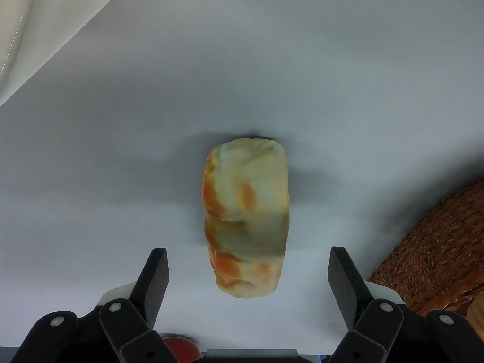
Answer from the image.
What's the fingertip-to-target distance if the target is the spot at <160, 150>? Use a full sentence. Right now, the spot at <160, 150> is 83 mm from the gripper tips.
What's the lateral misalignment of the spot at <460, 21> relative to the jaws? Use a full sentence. Taken left-right from the claw, the spot at <460, 21> is located 100 mm to the right.
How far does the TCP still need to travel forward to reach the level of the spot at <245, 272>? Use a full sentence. In the pointing direction, the distance still to close between the jaws and the spot at <245, 272> is 7 mm.
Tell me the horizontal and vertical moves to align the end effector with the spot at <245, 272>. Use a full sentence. Depth aside, aligning with the spot at <245, 272> needs a move of 1 mm to the left and 22 mm down.
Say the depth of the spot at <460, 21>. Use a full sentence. The distance between the lens and the spot at <460, 21> is 139 mm.
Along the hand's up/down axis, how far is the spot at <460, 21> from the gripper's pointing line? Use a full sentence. In tool coordinates, the vertical delta from the gripper's pointing axis to the spot at <460, 21> is 117 mm up.
